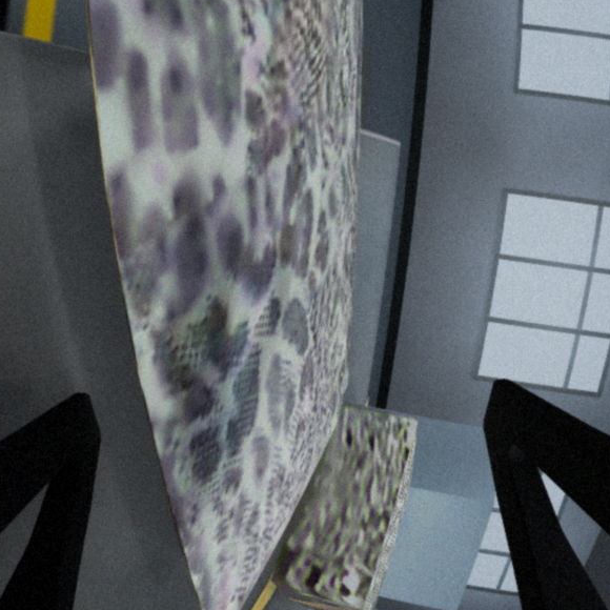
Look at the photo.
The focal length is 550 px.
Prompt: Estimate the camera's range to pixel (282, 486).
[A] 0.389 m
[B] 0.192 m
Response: [B] 0.192 m

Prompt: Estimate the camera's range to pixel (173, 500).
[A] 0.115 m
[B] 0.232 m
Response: [A] 0.115 m

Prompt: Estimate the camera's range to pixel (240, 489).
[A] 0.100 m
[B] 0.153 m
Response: [B] 0.153 m

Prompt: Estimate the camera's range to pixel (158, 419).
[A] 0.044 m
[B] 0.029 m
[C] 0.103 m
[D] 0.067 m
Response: [C] 0.103 m

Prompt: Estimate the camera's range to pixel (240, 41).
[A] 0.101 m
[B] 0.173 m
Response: [A] 0.101 m

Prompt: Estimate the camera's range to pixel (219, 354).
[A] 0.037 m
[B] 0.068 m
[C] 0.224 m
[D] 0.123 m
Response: [D] 0.123 m

